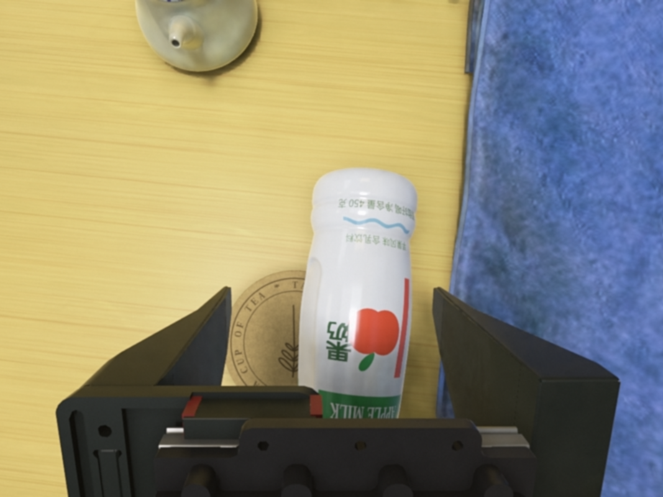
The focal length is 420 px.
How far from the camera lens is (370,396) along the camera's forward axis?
0.222m

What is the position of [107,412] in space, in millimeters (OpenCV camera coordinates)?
(-52, 38, 94)

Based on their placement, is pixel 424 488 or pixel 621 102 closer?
pixel 424 488

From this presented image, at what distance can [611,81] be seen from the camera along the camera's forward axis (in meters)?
0.281

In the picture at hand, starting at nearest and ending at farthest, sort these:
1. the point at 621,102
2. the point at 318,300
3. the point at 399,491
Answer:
the point at 399,491 < the point at 318,300 < the point at 621,102

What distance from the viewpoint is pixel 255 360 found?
280 millimetres

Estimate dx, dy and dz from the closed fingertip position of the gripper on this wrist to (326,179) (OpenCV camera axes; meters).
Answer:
(-0.003, -0.070, 0.065)

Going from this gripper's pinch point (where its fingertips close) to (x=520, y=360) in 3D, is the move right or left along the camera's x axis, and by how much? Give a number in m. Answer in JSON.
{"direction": "right", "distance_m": 0.050}

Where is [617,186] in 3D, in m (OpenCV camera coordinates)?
(0.182, -0.039, 0.278)

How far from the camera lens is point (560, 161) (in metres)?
0.285

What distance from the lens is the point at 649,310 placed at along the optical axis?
0.267 metres

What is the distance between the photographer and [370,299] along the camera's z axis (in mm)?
226

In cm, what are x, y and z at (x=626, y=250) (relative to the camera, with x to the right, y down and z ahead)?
(18.4, 0.1, 27.3)

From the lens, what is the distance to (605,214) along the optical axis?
0.910 feet

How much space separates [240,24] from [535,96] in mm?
206

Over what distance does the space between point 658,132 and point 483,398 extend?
0.244m

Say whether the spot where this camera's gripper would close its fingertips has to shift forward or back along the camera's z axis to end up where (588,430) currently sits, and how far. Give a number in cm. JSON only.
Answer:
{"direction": "back", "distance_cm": 7.3}

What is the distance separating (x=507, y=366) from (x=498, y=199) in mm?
190

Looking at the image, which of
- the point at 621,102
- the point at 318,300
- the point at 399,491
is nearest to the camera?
the point at 399,491

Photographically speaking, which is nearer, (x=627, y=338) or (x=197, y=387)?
(x=197, y=387)

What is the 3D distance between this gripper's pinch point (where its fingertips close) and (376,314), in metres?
0.050

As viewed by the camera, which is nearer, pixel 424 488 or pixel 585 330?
pixel 424 488

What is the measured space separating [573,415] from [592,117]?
240 mm

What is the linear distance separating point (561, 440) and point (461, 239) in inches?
7.62

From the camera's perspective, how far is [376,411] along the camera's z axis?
0.223 metres

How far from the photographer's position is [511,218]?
0.287 metres
